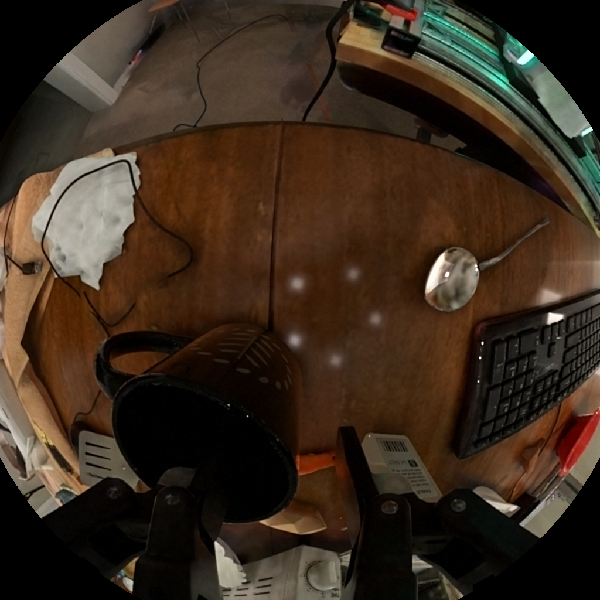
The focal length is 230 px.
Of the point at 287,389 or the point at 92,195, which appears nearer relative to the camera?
the point at 287,389

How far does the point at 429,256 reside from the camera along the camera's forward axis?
0.152 metres

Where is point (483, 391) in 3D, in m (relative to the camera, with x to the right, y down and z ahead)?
(0.158, 0.078, 0.147)

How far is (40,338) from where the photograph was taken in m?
0.168

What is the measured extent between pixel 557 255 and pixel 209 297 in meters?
0.366

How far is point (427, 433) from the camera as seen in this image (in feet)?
0.548

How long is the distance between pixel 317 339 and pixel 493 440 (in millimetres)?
210

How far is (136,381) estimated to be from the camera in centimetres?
6.4

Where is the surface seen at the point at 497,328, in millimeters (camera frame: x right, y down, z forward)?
(166, 24, 145)

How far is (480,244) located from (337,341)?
146 millimetres

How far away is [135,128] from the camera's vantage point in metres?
0.853

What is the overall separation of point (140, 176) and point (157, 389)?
0.173 m

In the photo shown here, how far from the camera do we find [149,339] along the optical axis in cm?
13.2

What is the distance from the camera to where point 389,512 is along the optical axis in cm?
3.8

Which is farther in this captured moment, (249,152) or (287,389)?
(249,152)

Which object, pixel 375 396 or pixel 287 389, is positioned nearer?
pixel 287 389

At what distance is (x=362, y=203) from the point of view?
149 millimetres
